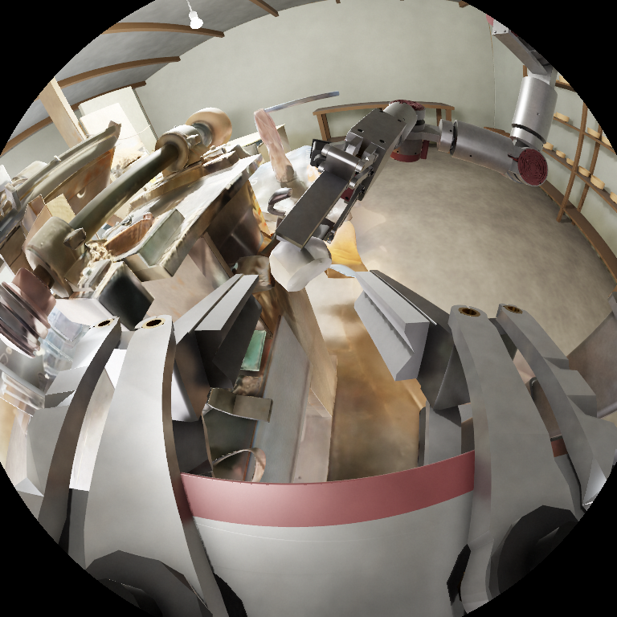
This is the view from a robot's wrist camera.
camera to the thick metal cylinder at (98,206) distance pls
1) 9 inches
2) 18 inches
3) 13 inches
4) 26 inches
-> 1
Please give distance of the pinkish-brown tapered handle at (281,173) from the surface at (155,379).
1) 63 inches
2) 32 inches
-> 2
How much extra depth does the pinkish-brown tapered handle at (281,173) have over the surface at (378,141)?
1) 8 inches
2) 13 inches
3) 21 inches
-> 3
What is the range offset of the surface at (243,222) behind the surface at (226,362)?
1) 20 inches
2) 14 inches
3) 10 inches
4) 7 inches
-> 2
Distance, the surface at (243,222) to the surface at (378,141)?
1) 13 inches
2) 18 inches
-> 1
Need the farther of the surface at (233,230) and the surface at (426,312) from the camera.
1) the surface at (233,230)
2) the surface at (426,312)
-> 1
